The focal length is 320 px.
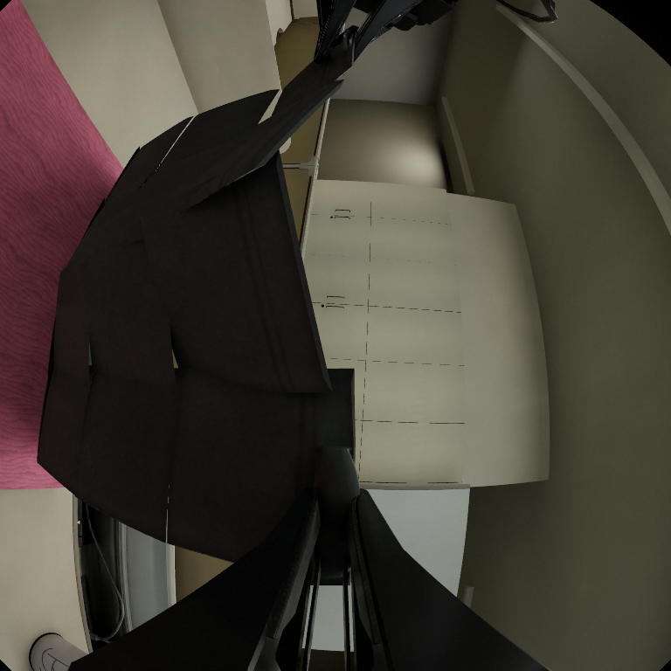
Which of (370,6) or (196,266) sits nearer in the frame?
(196,266)

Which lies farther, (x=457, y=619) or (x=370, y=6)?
(x=370, y=6)

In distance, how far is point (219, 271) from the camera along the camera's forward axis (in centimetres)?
11.2

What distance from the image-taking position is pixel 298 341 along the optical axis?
0.358ft

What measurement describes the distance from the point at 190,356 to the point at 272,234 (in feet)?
0.220

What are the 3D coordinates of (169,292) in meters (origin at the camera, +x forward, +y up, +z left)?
(0.125, 0.019, 0.071)

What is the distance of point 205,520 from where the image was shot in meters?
0.105

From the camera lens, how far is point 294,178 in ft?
2.500

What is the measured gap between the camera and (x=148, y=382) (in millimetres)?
136

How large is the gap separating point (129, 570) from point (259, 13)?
1054 mm

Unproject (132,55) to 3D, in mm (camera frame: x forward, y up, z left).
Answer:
(315, 472, 343)

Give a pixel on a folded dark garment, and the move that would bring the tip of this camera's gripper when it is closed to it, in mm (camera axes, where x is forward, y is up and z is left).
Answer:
[134, 292], offset (46, 72, 96)

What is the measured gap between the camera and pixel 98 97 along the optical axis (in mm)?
289

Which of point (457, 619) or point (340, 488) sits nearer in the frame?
point (457, 619)

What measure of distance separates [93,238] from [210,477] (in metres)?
0.183

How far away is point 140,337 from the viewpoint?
13.5cm

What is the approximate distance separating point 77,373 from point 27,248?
0.476 feet

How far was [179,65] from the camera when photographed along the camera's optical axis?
1.481 feet
